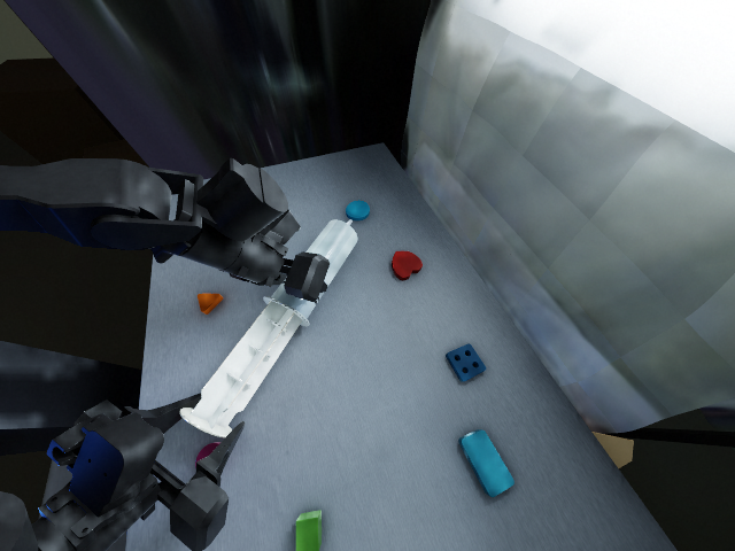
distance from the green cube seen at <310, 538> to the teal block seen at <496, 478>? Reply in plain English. Estimated: 236 mm.
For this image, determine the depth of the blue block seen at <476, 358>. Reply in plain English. Approximately 384 mm.
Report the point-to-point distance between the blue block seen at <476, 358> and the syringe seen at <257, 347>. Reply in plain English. 341 mm or so.
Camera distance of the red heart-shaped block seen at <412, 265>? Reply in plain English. Maybe 470 mm.
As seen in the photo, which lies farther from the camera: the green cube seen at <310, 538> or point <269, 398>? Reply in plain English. Looks like point <269, 398>.
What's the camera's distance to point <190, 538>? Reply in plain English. Its depth is about 218 mm.
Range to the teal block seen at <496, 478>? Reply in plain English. It's roughly 307 mm from the lens.
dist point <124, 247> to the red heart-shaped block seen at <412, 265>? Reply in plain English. Just about 400 mm.
